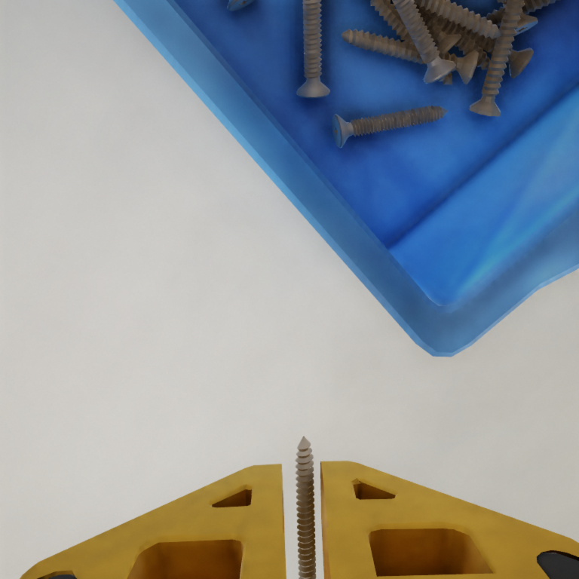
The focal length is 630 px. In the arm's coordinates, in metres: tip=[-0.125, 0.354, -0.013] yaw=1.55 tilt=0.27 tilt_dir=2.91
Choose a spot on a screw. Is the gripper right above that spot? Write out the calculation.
Screw: pixel (423, 42)
Spot straight below the gripper: (278, 347)
Offset right in the picture: about 0.029 m
Offset up in the picture: about 0.066 m
Picture right, in the arm's axes = (cos(yaw), sin(yaw)) = (cos(1.55), sin(1.55)) = (0.021, 1.000)
Picture up, in the arm's axes = (-sin(yaw), cos(yaw)) = (-1.000, 0.021)
Move = offset right * picture right + offset up * picture up = 0.029 * (0.021, 1.000) + 0.066 * (-1.000, 0.021) = (-0.065, 0.030) m
Target = tip + move = (-0.125, 0.354) + (-0.065, 0.030) = (-0.190, 0.384) m
Length of the move = sqrt((-0.065)^2 + 0.030^2) = 0.072 m
Lined up (within 0.02 m)? 0.072 >= 0.02, so no
